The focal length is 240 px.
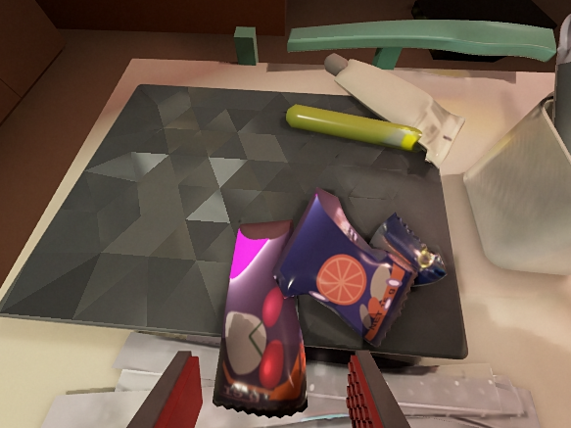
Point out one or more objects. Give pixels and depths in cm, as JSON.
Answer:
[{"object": "purple packet", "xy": [256, 331], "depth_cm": 11.3}, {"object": "pale grey strip", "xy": [411, 379], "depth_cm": 14.5}, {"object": "candy packets", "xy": [363, 303], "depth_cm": 11.9}]

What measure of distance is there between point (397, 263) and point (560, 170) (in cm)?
10.9

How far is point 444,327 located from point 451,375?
47 millimetres

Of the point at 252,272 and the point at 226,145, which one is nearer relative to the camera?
the point at 252,272

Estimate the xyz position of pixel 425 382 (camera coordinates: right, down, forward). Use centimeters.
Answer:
(8.6, 10.3, 14.4)

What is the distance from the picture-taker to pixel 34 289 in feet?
0.448

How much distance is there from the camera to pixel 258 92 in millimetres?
210

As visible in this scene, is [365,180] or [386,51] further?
[386,51]

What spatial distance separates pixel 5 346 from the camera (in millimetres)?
158

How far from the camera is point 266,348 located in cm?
10.8

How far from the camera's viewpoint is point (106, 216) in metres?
0.157

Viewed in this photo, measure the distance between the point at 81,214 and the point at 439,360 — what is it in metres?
0.255

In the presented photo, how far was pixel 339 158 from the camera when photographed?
0.583 ft

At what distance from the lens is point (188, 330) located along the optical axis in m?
0.127

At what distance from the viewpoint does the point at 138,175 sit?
171 millimetres

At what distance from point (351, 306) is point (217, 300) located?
73 mm

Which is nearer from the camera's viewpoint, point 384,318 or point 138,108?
point 384,318

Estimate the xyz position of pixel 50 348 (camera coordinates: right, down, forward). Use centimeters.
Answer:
(-15.6, 8.9, 15.7)
